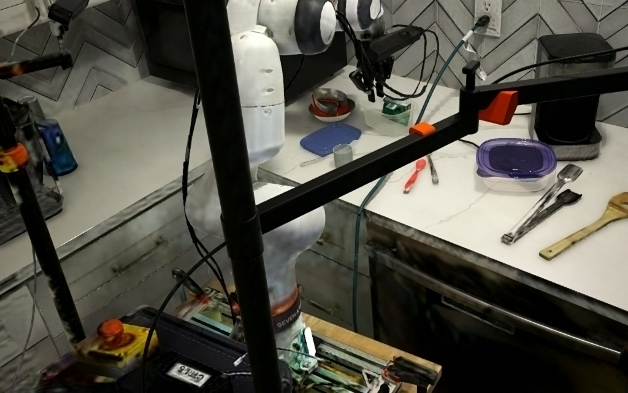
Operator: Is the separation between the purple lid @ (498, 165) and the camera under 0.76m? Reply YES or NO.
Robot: NO.
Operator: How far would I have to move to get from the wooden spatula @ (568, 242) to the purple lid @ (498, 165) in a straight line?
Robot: 0.26m.
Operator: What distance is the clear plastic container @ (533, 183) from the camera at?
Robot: 1.36m.
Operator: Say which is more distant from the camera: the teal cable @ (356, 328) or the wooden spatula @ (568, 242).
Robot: The teal cable.
